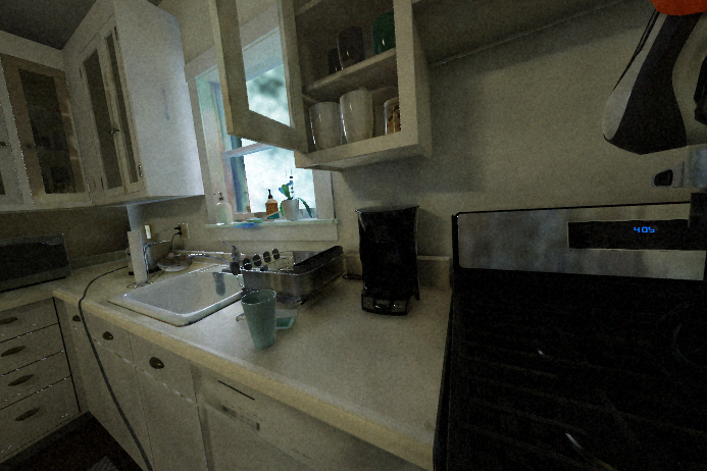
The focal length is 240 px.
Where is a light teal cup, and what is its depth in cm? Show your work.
Location: (264, 323)
Edges: (245, 319), (276, 319)
Size in pixels = 276 - 245 = 31 px
Actual size ≈ 7.3 cm
Depth = focal length * actual size / size in pixels = 240 * 7.3 / 31 = 56.5 cm
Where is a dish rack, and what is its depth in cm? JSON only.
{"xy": [318, 279], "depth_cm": 80.1}
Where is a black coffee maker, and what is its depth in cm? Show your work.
Location: (382, 238)
Edges: (387, 205), (387, 315)
Size in pixels = 315 - 205 = 110 px
Actual size ≈ 33.1 cm
Depth = focal length * actual size / size in pixels = 240 * 33.1 / 110 = 72.2 cm
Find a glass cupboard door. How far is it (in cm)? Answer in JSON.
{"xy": [244, 37], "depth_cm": 51.9}
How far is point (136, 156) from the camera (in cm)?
130.0
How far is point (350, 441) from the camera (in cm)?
41.6
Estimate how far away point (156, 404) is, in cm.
87.7
